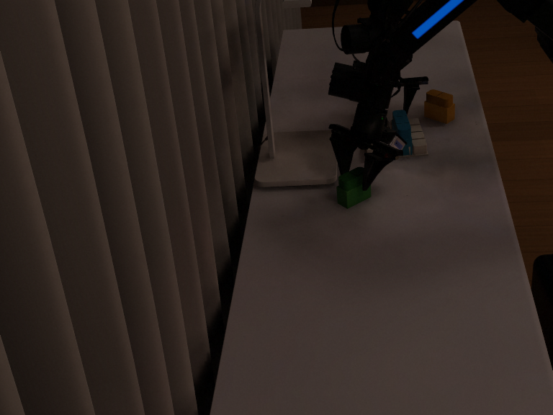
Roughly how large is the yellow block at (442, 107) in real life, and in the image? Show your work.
Physical size ≈ 7.0 cm
Edge pixels: (424, 101), (454, 111)
Size in pixels = √((454 − 424)² + (111 − 101)²) = 32 px
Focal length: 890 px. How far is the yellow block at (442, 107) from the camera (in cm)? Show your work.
Distance from the camera = focal length × physical size ÷ size in pixels = 890 × 7.0 ÷ 32 = 194.7 cm
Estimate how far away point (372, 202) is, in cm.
169.1
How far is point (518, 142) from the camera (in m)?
3.360
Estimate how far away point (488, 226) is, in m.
1.591
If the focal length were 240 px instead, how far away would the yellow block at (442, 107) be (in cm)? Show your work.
Distance from the camera = focal length × physical size ÷ size in pixels = 240 × 7.0 ÷ 32 = 52.5 cm
